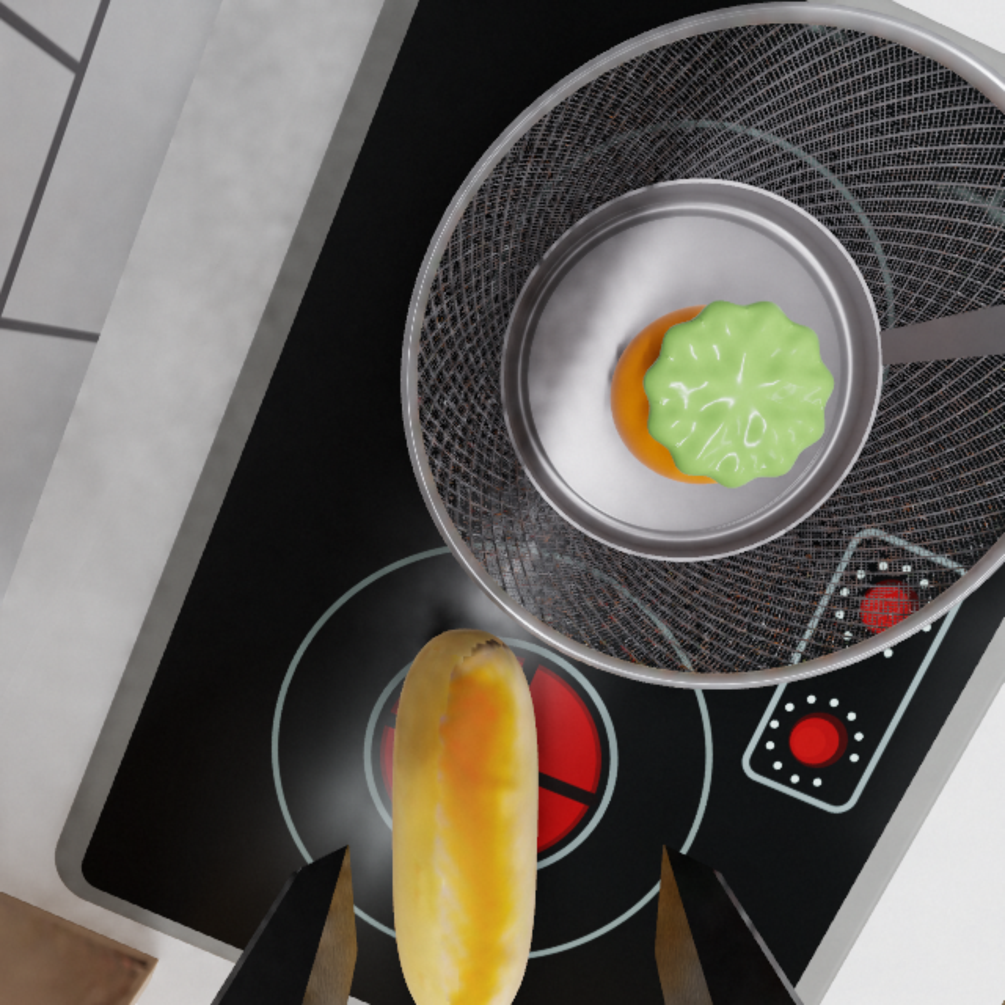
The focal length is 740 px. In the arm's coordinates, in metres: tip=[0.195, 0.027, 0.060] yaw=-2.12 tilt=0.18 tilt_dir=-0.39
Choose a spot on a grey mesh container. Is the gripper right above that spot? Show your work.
Grey mesh container: at (708, 219)
Where the gripper would land: (509, 793)
Error right in the picture ≈ 0.048 m
Error up in the picture ≈ 0.132 m
Picture right, in the arm's axes = (cos(yaw), sin(yaw)) = (cos(-2.12), sin(-2.12)) = (-0.522, -0.853)
Picture up, in the arm's axes = (-sin(yaw), cos(yaw)) = (0.853, -0.522)
Move = error right * picture right + error up * picture up = 0.048 * (-0.522, -0.853) + 0.132 * (0.853, -0.522) = (0.088, -0.110) m
Target = tip + move = (0.195, 0.027) + (0.088, -0.110) = (0.283, -0.083) m
Distance to move = sqrt(0.088^2 + (-0.110)^2) = 0.141 m
Lined up (within 0.02 m)? 0.141 >= 0.02, so no
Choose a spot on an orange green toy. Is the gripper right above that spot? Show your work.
Orange green toy: at (705, 388)
Where the gripper would land: (509, 793)
Error right in the picture ≈ 0.037 m
Error up in the picture ≈ 0.091 m
Picture right, in the arm's axes = (cos(yaw), sin(yaw)) = (cos(-2.12), sin(-2.12)) = (-0.522, -0.853)
Picture up, in the arm's axes = (-sin(yaw), cos(yaw)) = (0.853, -0.522)
Move = error right * picture right + error up * picture up = 0.037 * (-0.522, -0.853) + 0.091 * (0.853, -0.522) = (0.058, -0.079) m
Target = tip + move = (0.195, 0.027) + (0.058, -0.079) = (0.253, -0.052) m
Distance to move = sqrt(0.058^2 + (-0.079)^2) = 0.098 m
Lined up (within 0.02 m)? 0.098 >= 0.02, so no
